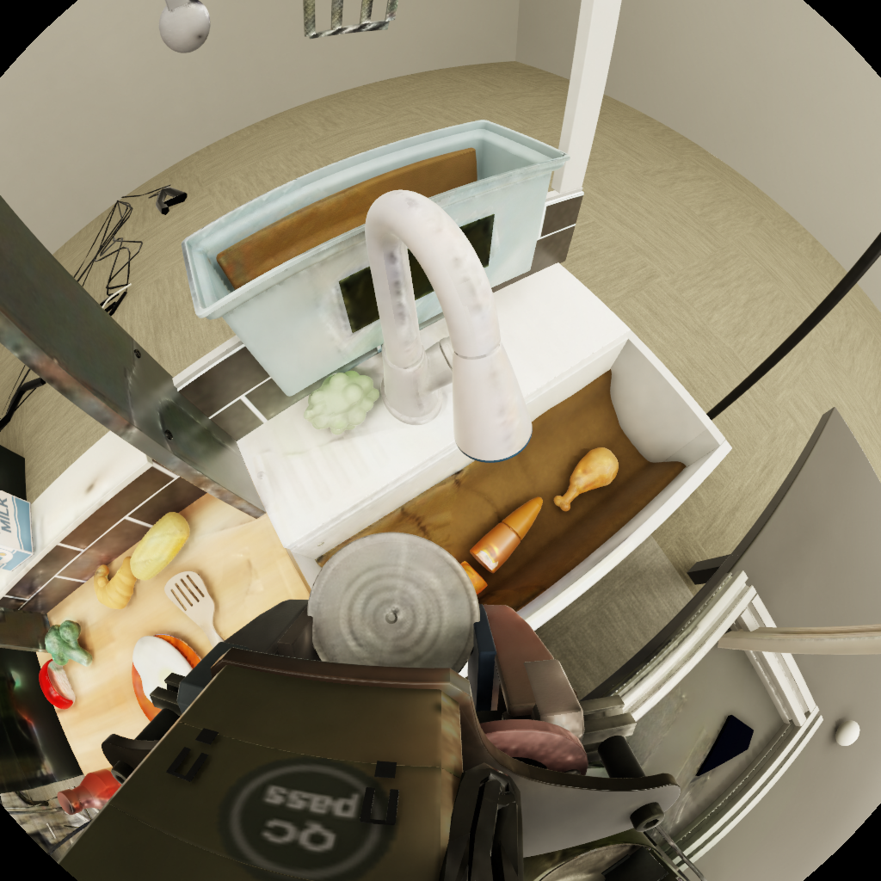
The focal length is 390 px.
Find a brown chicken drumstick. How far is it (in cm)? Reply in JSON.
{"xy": [597, 465], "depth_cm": 41.0}
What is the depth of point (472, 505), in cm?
41.4
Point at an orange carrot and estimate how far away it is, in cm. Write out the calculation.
Location: (490, 559)
Edge pixels: (480, 563), (512, 530)
Span in pixels = √((512 − 480)² + (563 − 530)²) = 46 px
Real span ≈ 4.6 cm
Distance = focal length × real span / span in pixels = 390 × 4.6 / 46 = 39.0 cm
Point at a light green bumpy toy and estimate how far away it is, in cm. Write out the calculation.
Location: (337, 391)
Edge pixels: (315, 428), (368, 376)
Span in pixels = √((368 − 315)² + (428 − 376)²) = 74 px
Real span ≈ 5.8 cm
Distance = focal length × real span / span in pixels = 390 × 5.8 / 74 = 30.6 cm
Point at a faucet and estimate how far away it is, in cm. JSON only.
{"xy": [453, 277], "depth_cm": 12.3}
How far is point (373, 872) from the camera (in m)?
0.013
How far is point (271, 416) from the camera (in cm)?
32.7
